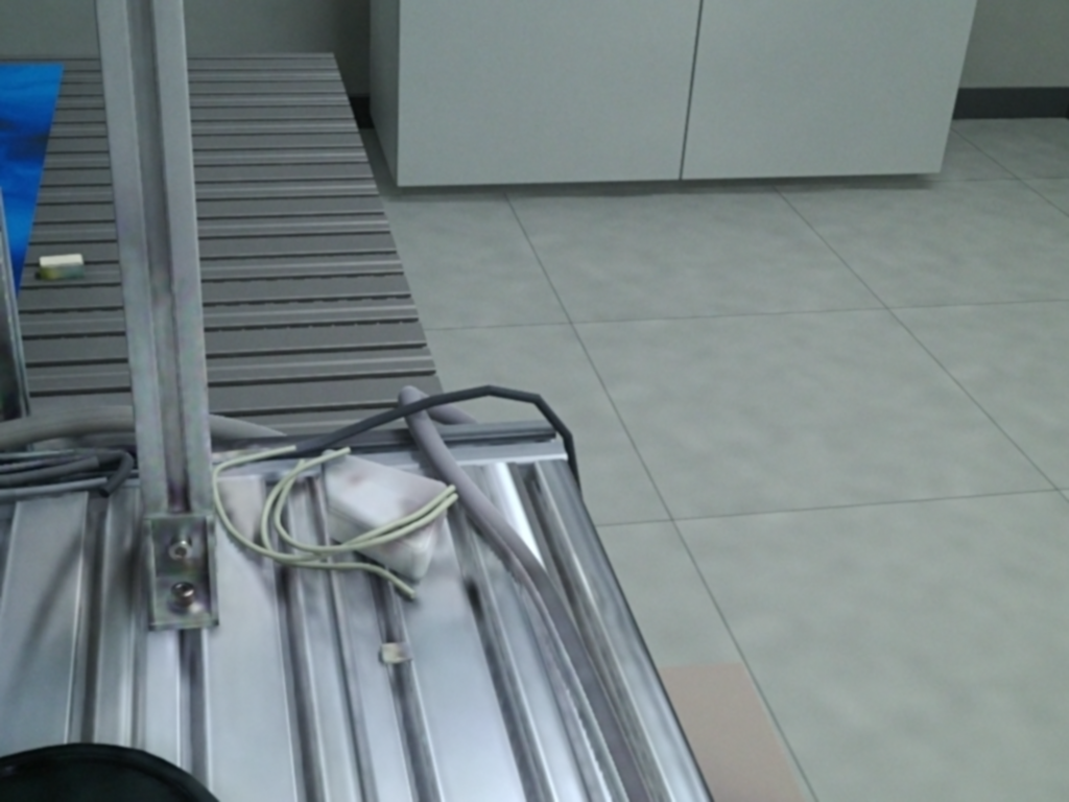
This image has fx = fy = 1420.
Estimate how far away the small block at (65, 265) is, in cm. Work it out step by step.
Physical size: about 3.1 cm
Edge pixels: (39, 268), (83, 264)
Size in the image = sqrt((83 - 39)^2 + (268 - 264)^2) = 44 px
Depth = focal length * physical size / size in the image = 1420 * 3.1 / 44 = 100.0 cm
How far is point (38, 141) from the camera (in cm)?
130.7
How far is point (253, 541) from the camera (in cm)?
63.3
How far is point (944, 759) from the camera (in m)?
1.606
